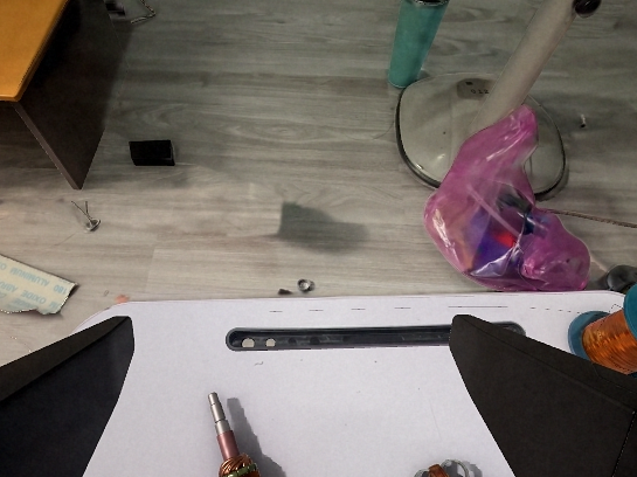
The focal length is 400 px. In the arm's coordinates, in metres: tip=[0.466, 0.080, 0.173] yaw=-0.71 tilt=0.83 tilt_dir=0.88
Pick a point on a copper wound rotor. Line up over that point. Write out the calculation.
Copper wound rotor: at (233, 471)
Spot straight below the gripper: (284, 429)
Gap right in the image ≈ -0.039 m
Gap up in the image ≈ -0.031 m
Image right, in the arm's axes = (cos(yaw), sin(yaw)) = (cos(-0.71), sin(-0.71)) = (0.758, -0.652)
Image up, in the arm's axes = (-sin(yaw), cos(yaw)) = (0.652, 0.758)
Move = gap right × image right + gap up × image up = -0.039 × (0.758, -0.652) + (-0.031) × (0.652, 0.758) = (-0.050, 0.002) m
Target = tip + move = (0.466, 0.080) + (-0.050, 0.002) = (0.416, 0.082) m
Distance to move = √((-0.050)² + 0.002²) = 0.050 m
Lined up before the move (within 0.02 m)? 0.050 ≥ 0.02, so no
